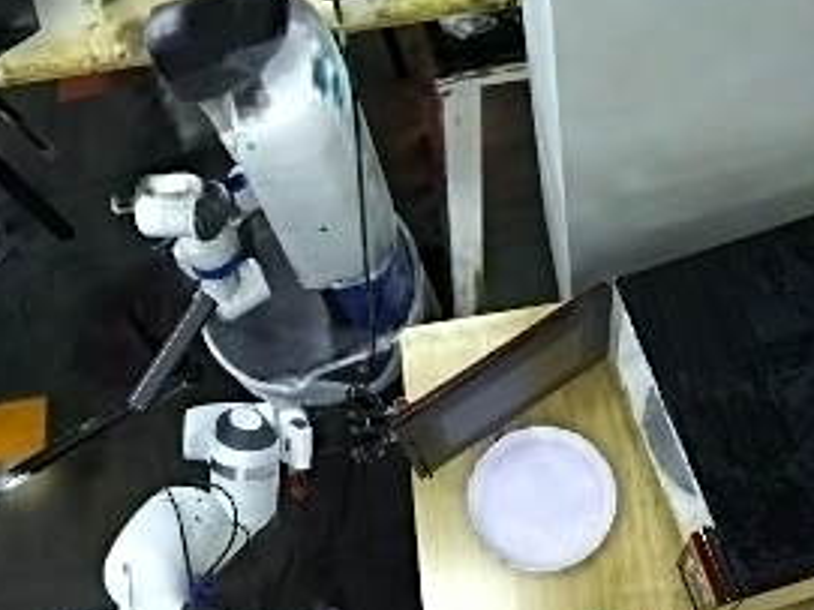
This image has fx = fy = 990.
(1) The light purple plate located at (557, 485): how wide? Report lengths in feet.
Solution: It's about 0.8 feet across.
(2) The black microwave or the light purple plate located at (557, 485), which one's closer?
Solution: I'd say the black microwave.
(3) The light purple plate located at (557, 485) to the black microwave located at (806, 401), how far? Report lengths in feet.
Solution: Looks like 1.5 feet.
